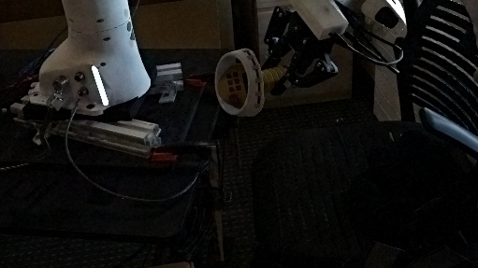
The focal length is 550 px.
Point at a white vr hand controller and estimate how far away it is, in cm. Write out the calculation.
Position in the image: (241, 80)
Edge pixels: (232, 114), (256, 58)
Span in the image = √((256 - 232)² + (114 - 58)²) = 61 px
Actual span ≈ 8.6 cm
Depth = focal length · actual span / span in the image = 550 · 8.6 / 61 = 77.5 cm
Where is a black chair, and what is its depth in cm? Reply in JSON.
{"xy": [413, 43], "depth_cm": 127.6}
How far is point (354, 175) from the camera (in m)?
1.294
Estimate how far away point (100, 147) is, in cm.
96.9
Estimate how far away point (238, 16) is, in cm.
276.7
